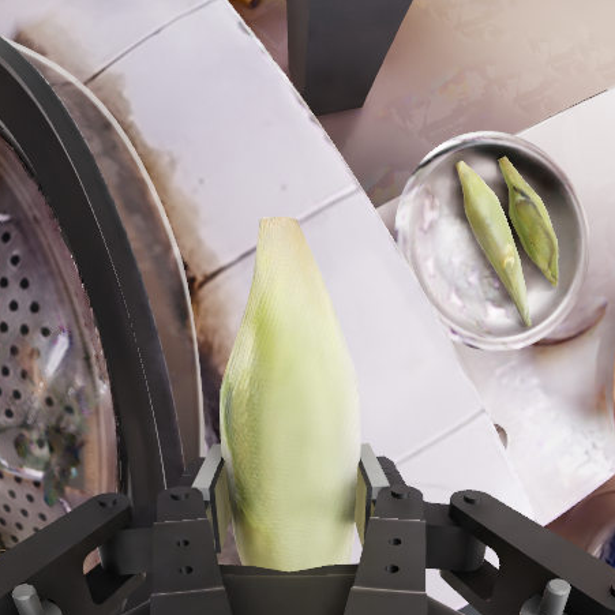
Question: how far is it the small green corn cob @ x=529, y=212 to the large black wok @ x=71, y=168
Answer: roughly 498mm

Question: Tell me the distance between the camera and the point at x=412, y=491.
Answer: roughly 105mm

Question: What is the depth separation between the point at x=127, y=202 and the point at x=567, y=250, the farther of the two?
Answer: roughly 307mm

